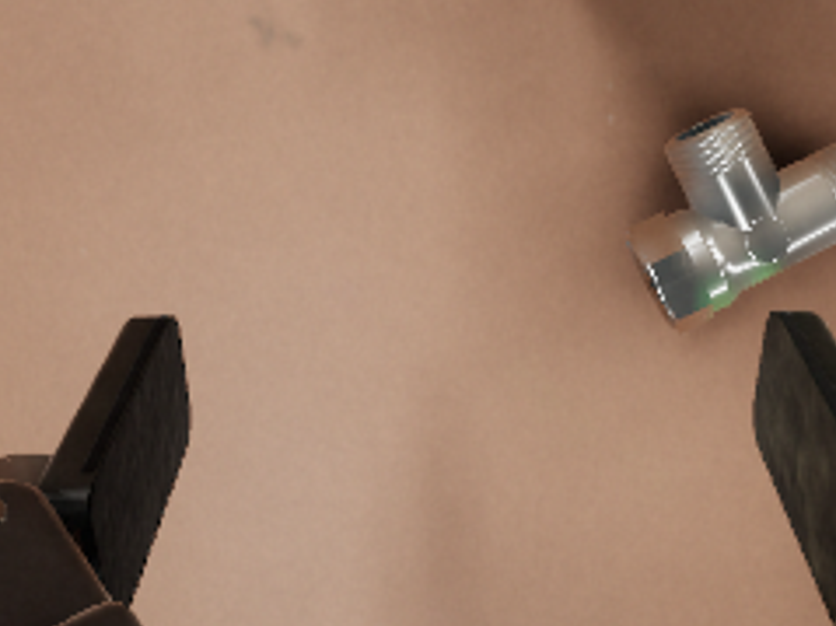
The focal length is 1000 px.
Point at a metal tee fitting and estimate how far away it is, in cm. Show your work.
Position in the image: (767, 232)
Edges: (698, 122), (781, 268)
Size in pixels = √((781 - 698)² + (268 - 122)²) = 168 px
Real size ≈ 3.9 cm
Depth = focal length × real size / size in pixels = 1000 × 3.9 / 168 = 23.2 cm
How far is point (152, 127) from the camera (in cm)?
24.6
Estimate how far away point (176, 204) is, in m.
0.249
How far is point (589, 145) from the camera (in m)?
0.243
